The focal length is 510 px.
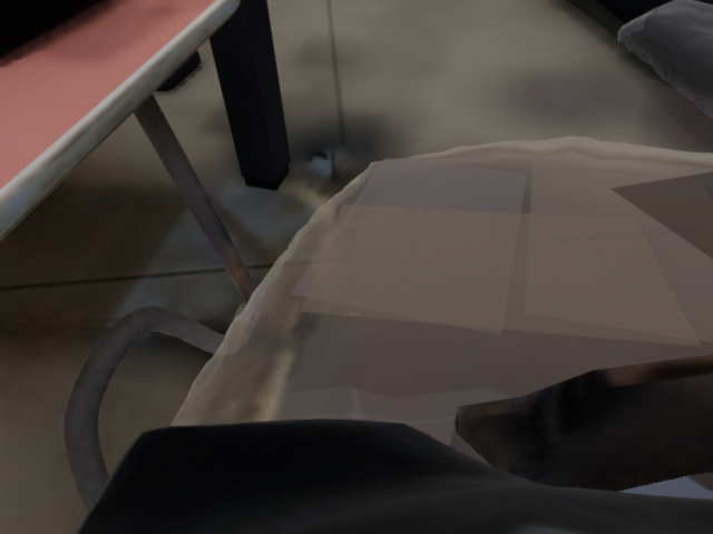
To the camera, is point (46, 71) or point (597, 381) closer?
point (597, 381)

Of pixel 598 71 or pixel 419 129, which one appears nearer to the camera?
pixel 419 129

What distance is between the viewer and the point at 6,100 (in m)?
0.188

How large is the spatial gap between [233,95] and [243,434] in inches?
15.68

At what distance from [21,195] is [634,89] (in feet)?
2.518

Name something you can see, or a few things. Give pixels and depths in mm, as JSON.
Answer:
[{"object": "translucent plastic sleeve", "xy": [486, 279], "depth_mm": 314}]

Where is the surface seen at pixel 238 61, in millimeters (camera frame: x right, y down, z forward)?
(-108, -189, 467)

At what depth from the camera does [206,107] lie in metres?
0.709

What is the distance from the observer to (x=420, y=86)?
0.732 metres

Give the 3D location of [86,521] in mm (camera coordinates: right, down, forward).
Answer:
(-86, 81, 161)

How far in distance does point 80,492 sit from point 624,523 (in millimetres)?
278

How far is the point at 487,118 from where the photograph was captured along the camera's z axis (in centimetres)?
66.3

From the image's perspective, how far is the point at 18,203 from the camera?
0.152m

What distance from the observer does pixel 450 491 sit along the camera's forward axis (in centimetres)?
12.0

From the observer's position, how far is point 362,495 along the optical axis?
0.425 feet

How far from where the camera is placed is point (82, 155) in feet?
0.573

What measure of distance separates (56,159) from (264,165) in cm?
39.0

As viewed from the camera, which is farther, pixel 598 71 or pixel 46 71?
pixel 598 71
